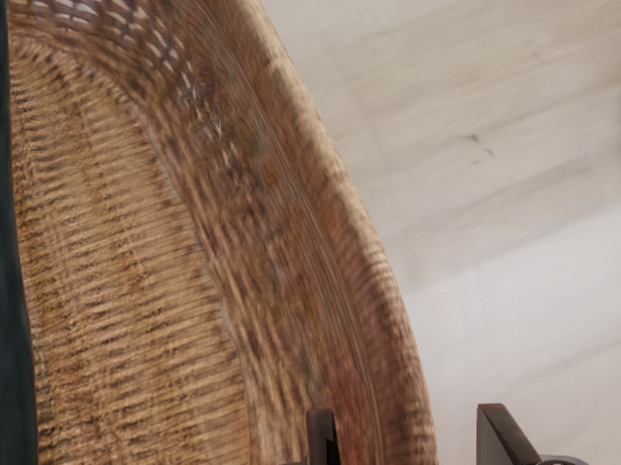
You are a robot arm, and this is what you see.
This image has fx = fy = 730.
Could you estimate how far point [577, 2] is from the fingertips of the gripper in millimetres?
227 millimetres.
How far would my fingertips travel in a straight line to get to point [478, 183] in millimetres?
130 millimetres.
